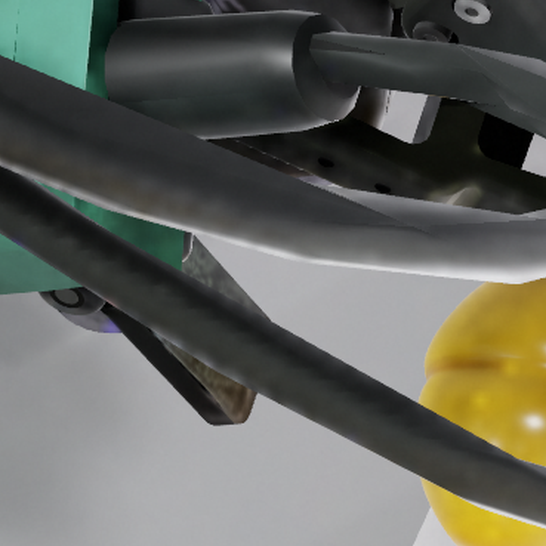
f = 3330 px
### I'd like to know how much farther pixel <31, 483> is than pixel <293, 56> from where the camera is.
Approximately 116.9 centimetres

### Between pixel <383, 293> and pixel <452, 210>, how far is it?
Approximately 123.1 centimetres

### Range to pixel <474, 169>?
Approximately 49.0 centimetres

### Where along the depth axis is pixel <383, 293>, counting from the camera?
Approximately 147.8 centimetres

### Quick check: how far is pixel <293, 56> from pixel <31, 483>?
Approximately 118.0 centimetres

### If you stretched a string from pixel <540, 199> straight to pixel <474, 169>, how long would it be?
Approximately 1.1 centimetres

### Work out how far pixel <341, 108> is from the camera's viewpoint.
Approximately 36.1 centimetres

